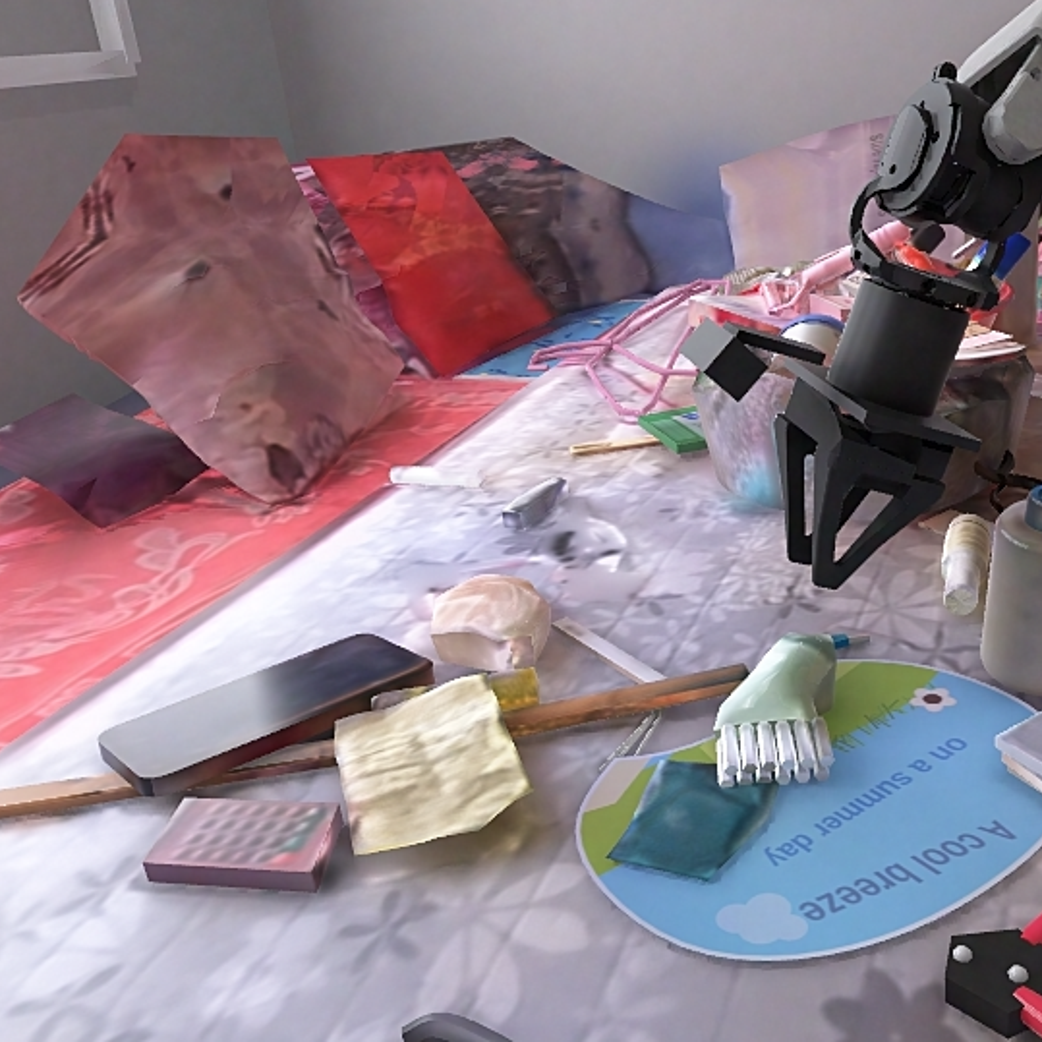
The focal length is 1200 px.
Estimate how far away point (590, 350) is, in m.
1.314
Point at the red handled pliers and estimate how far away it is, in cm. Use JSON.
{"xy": [1017, 967], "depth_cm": 41.9}
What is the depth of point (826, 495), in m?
0.588
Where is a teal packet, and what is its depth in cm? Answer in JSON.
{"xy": [665, 836], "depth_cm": 52.2}
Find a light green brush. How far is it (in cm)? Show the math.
Position in the image: (764, 729)
Endpoints: (719, 708), (829, 711)
Size in pixels = √((829 − 719)² + (711 − 708)²) = 110 px
Actual size ≈ 5.6 cm
Distance from the camera = focal length × actual size / size in pixels = 1200 × 5.6 / 110 = 61.1 cm
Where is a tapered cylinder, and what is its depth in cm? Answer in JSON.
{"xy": [1037, 625], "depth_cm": 58.2}
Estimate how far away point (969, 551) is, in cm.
71.4
